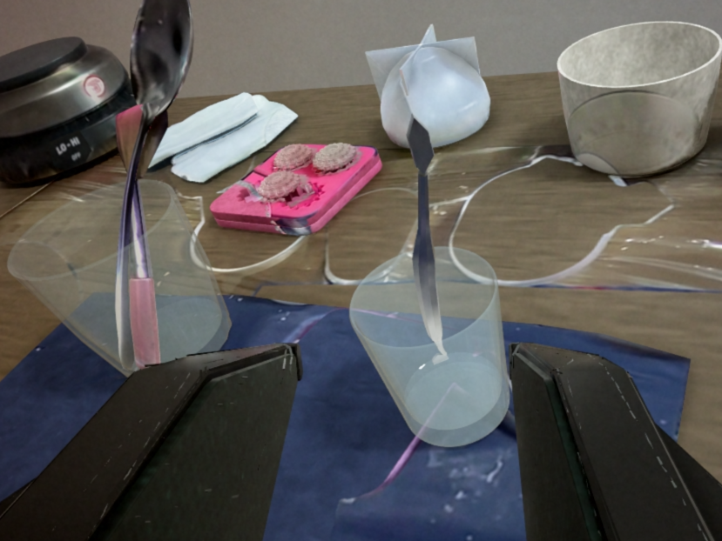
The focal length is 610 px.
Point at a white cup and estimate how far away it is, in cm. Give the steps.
Location: (637, 115)
Edges: (563, 108), (716, 89)
Size in pixels = √((716 − 563)² + (108 − 89)²) = 154 px
True size ≈ 7.9 cm
Distance = focal length × true size / size in pixels = 610 × 7.9 / 154 = 31.3 cm
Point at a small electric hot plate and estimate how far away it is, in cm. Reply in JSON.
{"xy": [16, 131], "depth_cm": 48.5}
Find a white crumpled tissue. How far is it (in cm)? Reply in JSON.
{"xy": [240, 123], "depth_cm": 51.0}
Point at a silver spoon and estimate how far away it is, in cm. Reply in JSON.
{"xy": [158, 18], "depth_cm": 27.1}
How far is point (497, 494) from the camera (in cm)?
21.4
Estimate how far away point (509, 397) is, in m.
0.244
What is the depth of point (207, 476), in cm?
5.8
